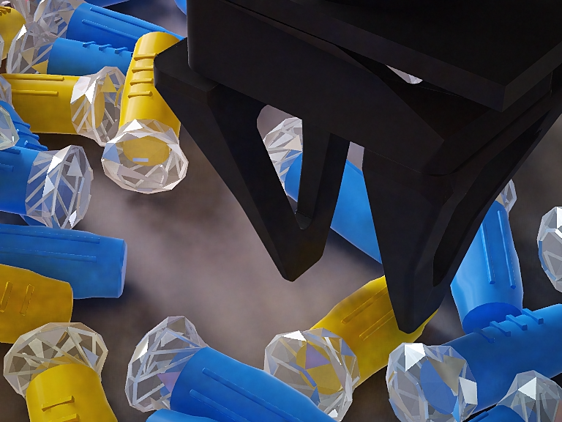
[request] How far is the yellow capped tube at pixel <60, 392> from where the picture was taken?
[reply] 323 millimeters
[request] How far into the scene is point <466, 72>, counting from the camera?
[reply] 253 millimeters
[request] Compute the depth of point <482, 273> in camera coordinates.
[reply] 361 millimeters
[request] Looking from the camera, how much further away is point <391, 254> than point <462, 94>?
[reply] 53 millimeters
